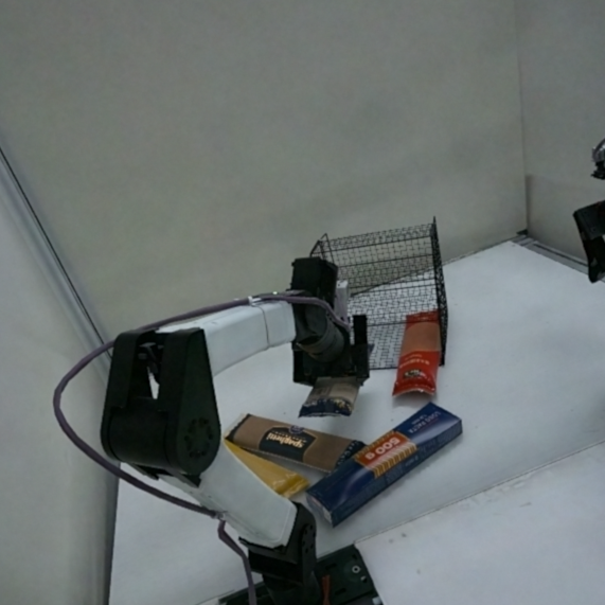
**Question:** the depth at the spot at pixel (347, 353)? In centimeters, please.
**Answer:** 77 centimeters

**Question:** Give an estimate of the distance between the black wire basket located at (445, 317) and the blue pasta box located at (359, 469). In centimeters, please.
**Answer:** 48 centimeters

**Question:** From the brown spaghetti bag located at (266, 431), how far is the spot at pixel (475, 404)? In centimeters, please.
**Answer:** 38 centimeters

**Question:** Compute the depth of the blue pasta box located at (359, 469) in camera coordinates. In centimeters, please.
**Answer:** 78 centimeters

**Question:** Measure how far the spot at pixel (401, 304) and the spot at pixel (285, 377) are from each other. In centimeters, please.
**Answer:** 36 centimeters

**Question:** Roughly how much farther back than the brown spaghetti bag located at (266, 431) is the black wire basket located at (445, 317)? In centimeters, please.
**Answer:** 21 centimeters

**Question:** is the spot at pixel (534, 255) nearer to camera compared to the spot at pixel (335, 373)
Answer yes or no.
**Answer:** No

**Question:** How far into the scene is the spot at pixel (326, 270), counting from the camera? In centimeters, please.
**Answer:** 71 centimeters

